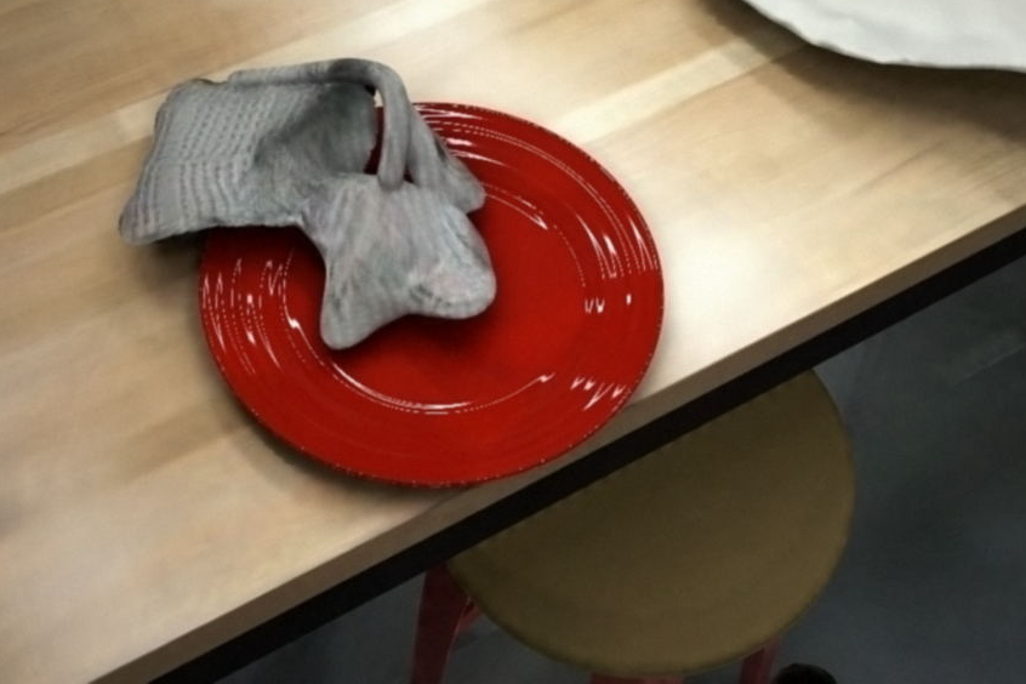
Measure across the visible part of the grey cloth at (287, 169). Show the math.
True span ≈ 23.0 cm
Edges: (161, 104), (495, 277)
Span in the image = sqrt((495 - 161)^2 + (277 - 104)^2) = 376 px
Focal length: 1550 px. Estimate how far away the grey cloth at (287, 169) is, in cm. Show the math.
Depth = focal length * true span / span in the image = 1550 * 23.0 / 376 = 94.8 cm
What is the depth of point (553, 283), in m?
0.909
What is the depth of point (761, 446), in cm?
124.4
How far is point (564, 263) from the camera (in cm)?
91.6
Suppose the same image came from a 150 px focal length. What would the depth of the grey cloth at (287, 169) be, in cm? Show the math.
Depth = focal length * true span / span in the image = 150 * 23.0 / 376 = 9.2 cm
